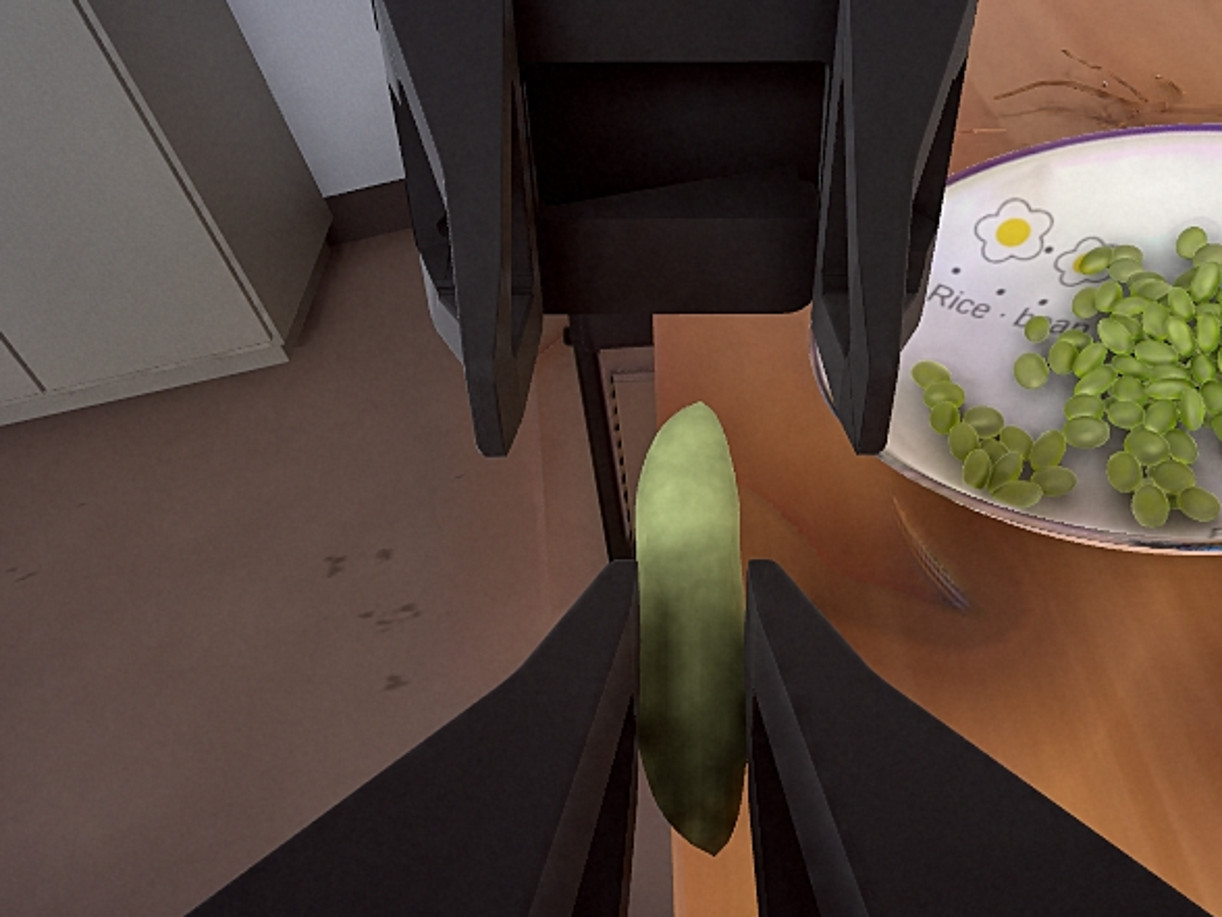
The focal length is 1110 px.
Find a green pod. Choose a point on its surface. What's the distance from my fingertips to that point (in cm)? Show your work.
Where the fingertips would meet: pixel (692, 604), depth ≈ 12.2 cm
Green pod: pixel (711, 624), depth ≈ 12.3 cm
Forward = object depth − fingertip depth = 12.3 − 12.2 = 0.1 cm
Right of the fingertips ≈ 0.2 cm
Down from the fingertips ≈ 0.2 cm
Straight-line distance = √(forward² + right² + down²) = √(0.1² + 0.2² + 0.2²) = 0.3 cm
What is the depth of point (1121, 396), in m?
0.331
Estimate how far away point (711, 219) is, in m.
0.197
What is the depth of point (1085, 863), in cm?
5.9
